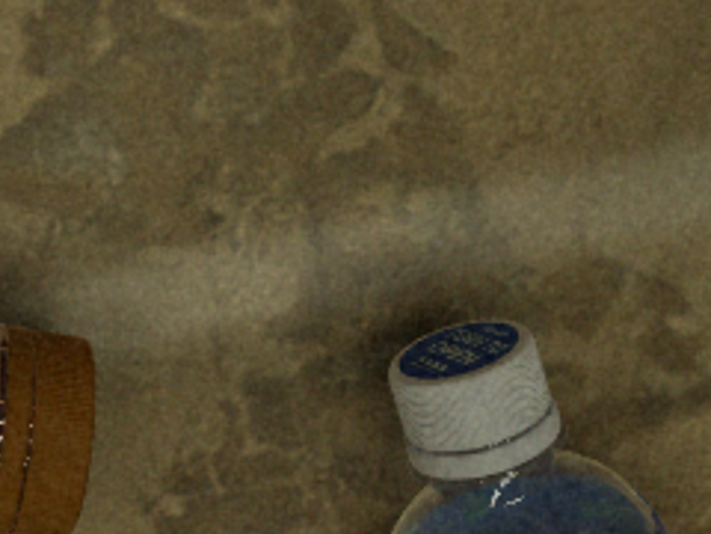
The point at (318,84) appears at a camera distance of 35.5 cm.
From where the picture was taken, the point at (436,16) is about 35.7 cm away.
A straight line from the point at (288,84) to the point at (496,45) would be 4.4 cm long.
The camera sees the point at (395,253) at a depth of 36.9 cm.
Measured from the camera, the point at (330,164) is 36.0 cm away.
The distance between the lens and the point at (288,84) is 35.4 cm.
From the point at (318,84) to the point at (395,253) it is 4.1 cm.
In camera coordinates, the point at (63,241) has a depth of 35.1 cm.
